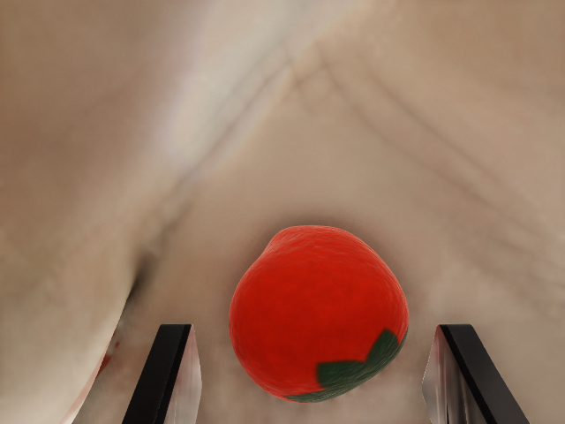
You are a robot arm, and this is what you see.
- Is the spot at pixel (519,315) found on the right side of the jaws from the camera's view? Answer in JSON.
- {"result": true}
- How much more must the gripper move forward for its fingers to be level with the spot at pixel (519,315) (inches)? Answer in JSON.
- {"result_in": 0.8}
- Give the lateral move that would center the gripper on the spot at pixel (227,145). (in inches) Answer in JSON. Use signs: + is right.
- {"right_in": -0.9}
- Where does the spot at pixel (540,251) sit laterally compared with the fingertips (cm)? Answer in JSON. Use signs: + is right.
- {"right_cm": 6.4}
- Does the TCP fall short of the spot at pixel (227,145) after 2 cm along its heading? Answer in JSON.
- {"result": true}
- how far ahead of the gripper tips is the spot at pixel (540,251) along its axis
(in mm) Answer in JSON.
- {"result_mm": 23}
